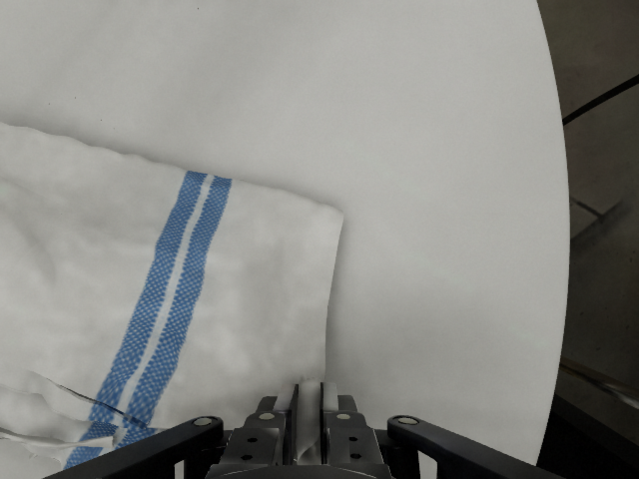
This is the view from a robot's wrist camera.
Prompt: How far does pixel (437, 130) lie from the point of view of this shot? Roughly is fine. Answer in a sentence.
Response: Its depth is about 9 inches.

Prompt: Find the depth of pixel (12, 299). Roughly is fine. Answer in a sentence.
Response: Its depth is about 7 inches.

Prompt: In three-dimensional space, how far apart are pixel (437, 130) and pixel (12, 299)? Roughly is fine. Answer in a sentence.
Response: It's about 9 inches.

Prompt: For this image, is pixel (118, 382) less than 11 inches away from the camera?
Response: Yes.

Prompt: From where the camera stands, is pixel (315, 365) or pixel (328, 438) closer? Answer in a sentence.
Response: That would be pixel (328, 438).

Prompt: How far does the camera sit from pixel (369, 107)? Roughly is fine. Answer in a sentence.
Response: It's roughly 9 inches from the lens.

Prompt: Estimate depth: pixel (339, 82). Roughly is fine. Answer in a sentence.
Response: I'd say 9 inches.

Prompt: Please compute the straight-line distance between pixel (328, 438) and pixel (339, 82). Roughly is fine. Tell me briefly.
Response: Around 7 inches.

